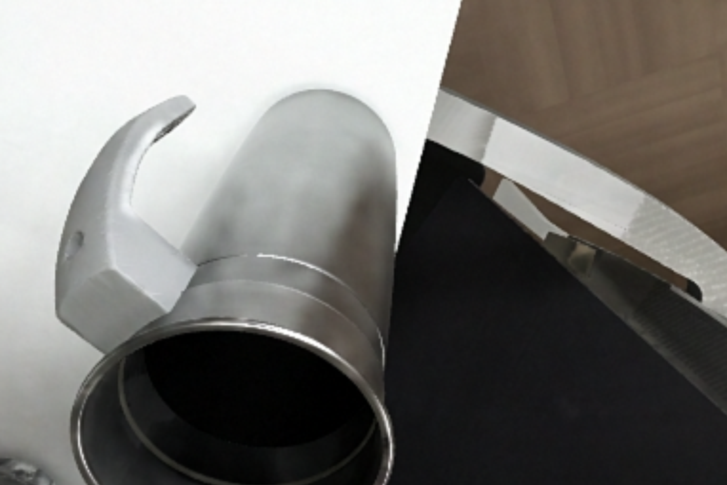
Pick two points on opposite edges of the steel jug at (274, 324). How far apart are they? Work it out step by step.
Physical size ~ 9.0 cm
Endpoints: (63, 324), (390, 324)
Apparent size = 390 - 63 = 327 px
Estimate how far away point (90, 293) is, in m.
0.138
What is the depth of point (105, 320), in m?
0.141
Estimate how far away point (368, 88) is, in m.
0.340
